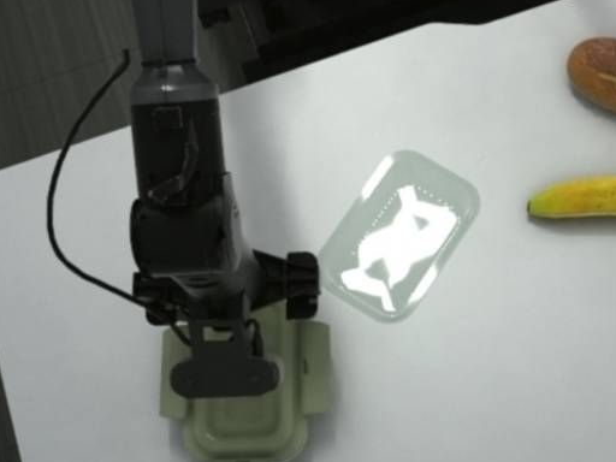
The estimated depth of the lunch box at pixel column 383, row 232 from the camera is 1003 mm.
Relative to the camera, the spot at column 267, row 238 sits at a depth of 1020 mm.
The distance between the camera and the spot at column 301, row 185 comes out to 1034 mm.
